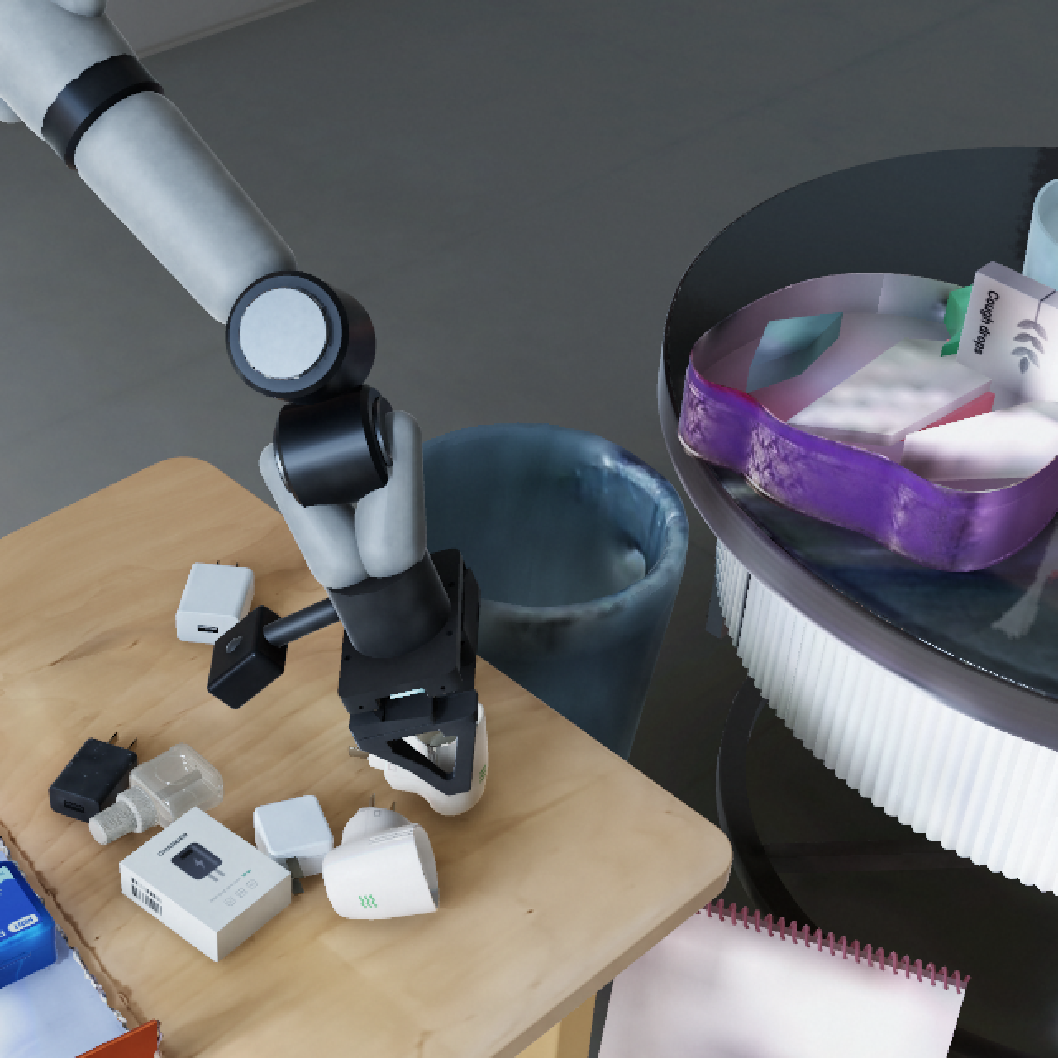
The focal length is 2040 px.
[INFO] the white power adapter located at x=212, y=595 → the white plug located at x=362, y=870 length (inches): 10
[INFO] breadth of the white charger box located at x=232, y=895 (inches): 3
